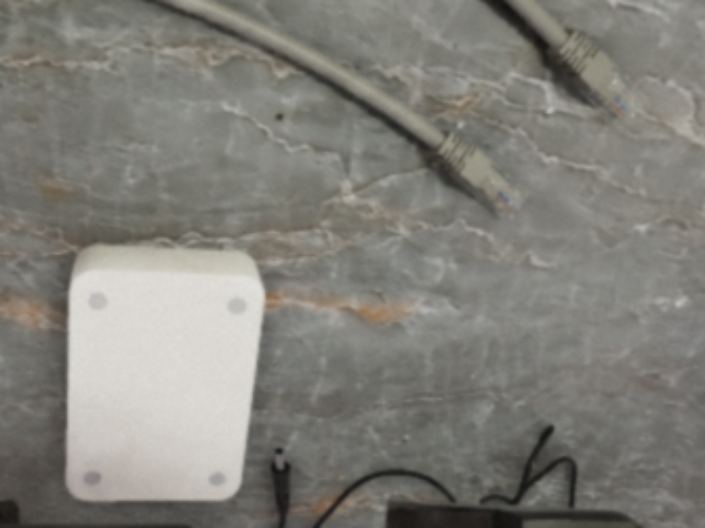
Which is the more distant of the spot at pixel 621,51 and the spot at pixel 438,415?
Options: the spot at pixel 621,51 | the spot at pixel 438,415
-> the spot at pixel 438,415
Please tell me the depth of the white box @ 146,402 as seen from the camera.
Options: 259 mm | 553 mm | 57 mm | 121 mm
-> 259 mm
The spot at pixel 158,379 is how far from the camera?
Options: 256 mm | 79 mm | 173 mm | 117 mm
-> 256 mm
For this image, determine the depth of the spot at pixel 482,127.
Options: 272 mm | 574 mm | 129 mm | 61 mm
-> 272 mm
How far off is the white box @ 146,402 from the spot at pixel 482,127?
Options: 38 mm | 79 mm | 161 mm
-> 161 mm
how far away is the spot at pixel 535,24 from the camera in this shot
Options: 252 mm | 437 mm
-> 252 mm
